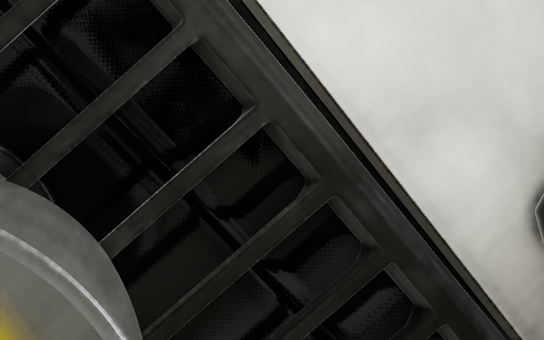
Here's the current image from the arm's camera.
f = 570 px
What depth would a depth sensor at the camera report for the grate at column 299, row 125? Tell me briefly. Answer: Maybe 0.273 meters.
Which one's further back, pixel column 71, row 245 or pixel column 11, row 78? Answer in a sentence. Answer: I'd go with pixel column 11, row 78.
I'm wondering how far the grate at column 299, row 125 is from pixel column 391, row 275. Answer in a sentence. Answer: The distance is about 0.106 meters.
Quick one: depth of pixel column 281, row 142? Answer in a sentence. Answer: It's 0.285 meters away.
